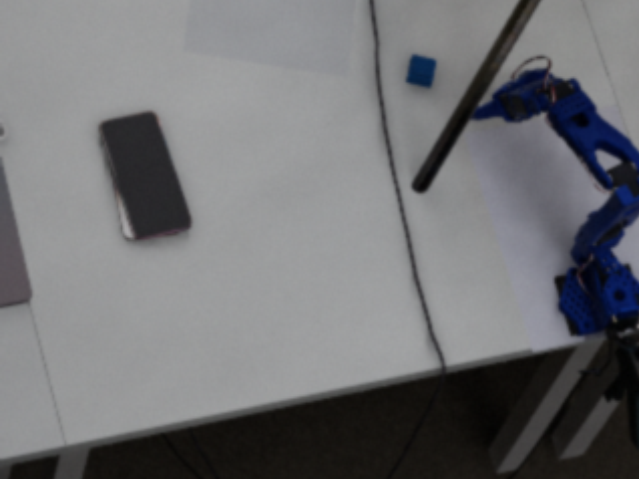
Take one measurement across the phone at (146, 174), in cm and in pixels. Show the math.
True span: about 7.5 cm
Edge pixels: (116, 184), (174, 166)
Span in the image = sqrt((174 - 116)^2 + (184 - 166)^2) = 61 px
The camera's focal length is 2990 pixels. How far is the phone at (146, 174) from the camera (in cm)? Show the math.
Depth = focal length * true span / span in the image = 2990 * 7.5 / 61 = 367.6 cm
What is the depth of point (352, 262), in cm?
368.2
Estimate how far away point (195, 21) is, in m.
3.772
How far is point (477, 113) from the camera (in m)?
3.705
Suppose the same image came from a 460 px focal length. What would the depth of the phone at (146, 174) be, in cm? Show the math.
Depth = focal length * true span / span in the image = 460 * 7.5 / 61 = 56.6 cm
